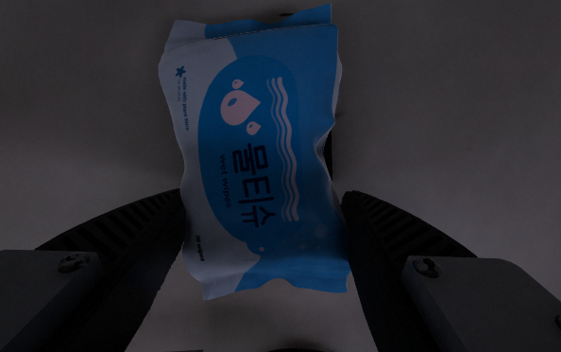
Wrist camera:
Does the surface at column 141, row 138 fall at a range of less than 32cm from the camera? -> yes
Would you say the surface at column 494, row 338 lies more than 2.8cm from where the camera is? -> yes
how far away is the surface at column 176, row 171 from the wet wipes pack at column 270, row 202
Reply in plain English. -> 10.4cm or so.
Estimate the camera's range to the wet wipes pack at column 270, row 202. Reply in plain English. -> Somewhere near 9.0cm.
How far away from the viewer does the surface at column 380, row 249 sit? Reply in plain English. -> The surface at column 380, row 249 sits about 8.2cm away.
